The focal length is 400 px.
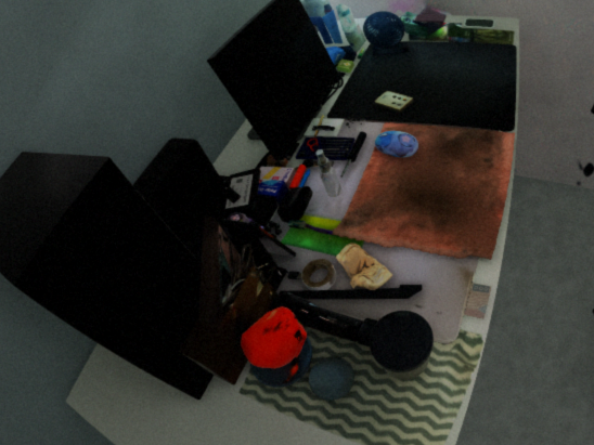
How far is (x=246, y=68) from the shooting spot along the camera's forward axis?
69.3 cm

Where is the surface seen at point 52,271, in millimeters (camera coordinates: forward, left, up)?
(355, 252, -48)

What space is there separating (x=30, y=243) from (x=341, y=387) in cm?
43.9

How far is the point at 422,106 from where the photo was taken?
85.9cm

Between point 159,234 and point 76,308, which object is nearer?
point 76,308

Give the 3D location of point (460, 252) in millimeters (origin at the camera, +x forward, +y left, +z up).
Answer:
(594, -258, -47)

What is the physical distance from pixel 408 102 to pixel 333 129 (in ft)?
0.611

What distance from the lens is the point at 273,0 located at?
0.759 meters

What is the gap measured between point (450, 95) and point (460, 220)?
0.379 m

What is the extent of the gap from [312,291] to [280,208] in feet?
0.649

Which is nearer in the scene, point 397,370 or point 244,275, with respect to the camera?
point 397,370

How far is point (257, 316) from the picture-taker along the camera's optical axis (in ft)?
2.009

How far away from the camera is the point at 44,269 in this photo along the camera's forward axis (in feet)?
1.138

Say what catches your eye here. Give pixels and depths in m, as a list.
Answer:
- orange-brown cloth (430,191): 0.694 m
- light blue mouse (392,141): 0.766 m
- computer tower (144,303): 0.470 m
- monitor (283,84): 0.780 m
- black desk mat (437,92): 0.876 m

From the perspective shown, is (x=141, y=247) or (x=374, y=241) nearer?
(x=141, y=247)

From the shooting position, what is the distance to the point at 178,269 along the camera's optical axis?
1.683 ft

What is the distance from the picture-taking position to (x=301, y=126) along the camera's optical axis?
83.2cm

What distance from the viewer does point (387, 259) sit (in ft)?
2.109
